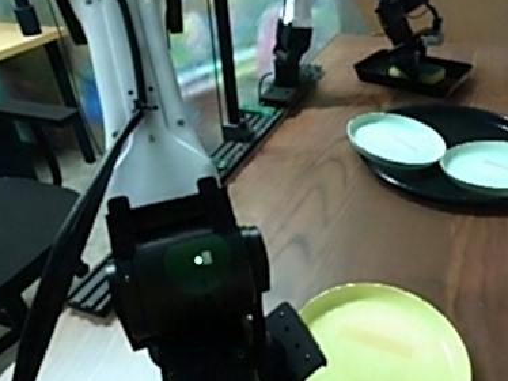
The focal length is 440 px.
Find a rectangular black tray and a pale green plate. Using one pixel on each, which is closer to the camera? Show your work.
Rectangular black tray: at (381, 71), depth ~ 118.4 cm
Pale green plate: at (409, 136), depth ~ 87.8 cm
Depths: 87.8 < 118.4
Answer: pale green plate
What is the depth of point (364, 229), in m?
0.67
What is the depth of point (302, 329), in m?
0.36
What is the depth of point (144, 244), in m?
0.23
